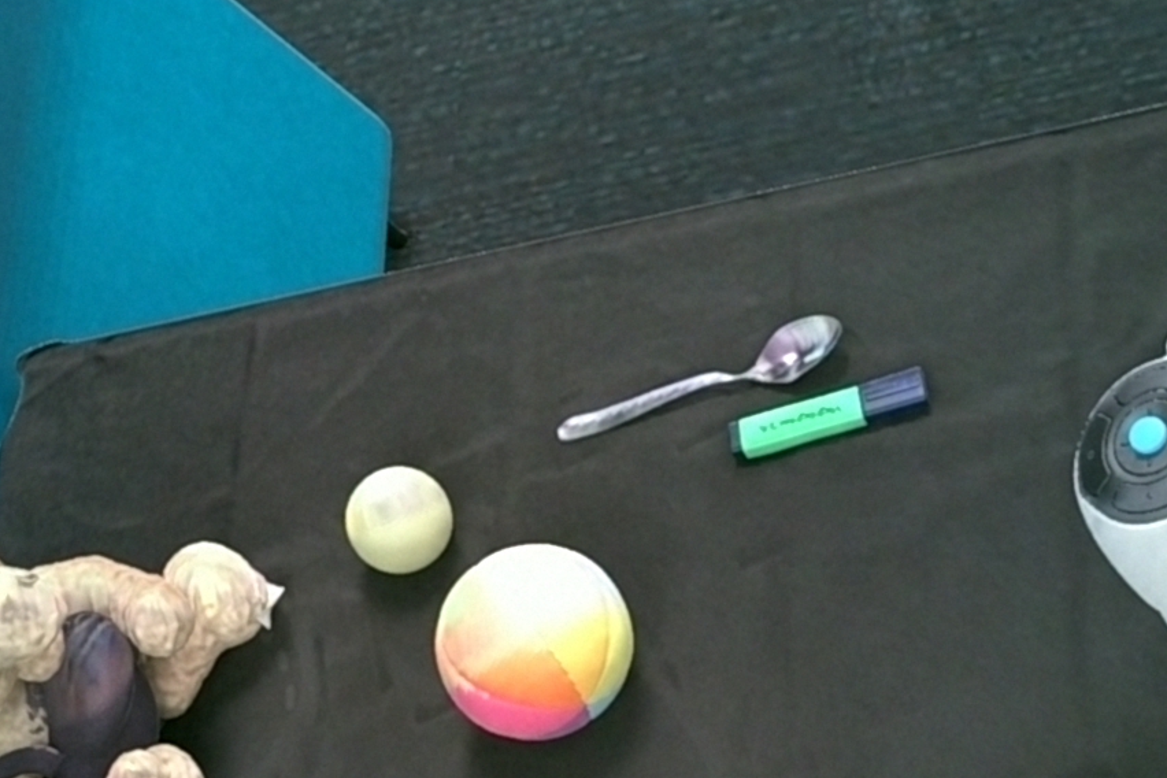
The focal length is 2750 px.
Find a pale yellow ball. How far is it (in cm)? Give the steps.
Location: (395, 533)
Edge pixels: (346, 519), (451, 519)
Size in pixels = 451 - 346 = 105 px
Physical size: about 6.3 cm
Distance from the camera = focal length * physical size / size in pixels = 2750 * 6.3 / 105 = 165.0 cm
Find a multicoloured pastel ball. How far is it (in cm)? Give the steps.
Location: (543, 610)
Edge pixels: (464, 712), (603, 572)
Size in pixels = sqrt((603 - 464)^2 + (712 - 572)^2) = 197 px
Physical size: about 11.1 cm
Distance from the camera = focal length * physical size / size in pixels = 2750 * 11.1 / 197 = 154.9 cm
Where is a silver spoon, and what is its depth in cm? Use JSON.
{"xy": [801, 336], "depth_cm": 164.2}
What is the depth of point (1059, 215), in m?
1.619
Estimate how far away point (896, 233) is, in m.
1.658
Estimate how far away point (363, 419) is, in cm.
175.2
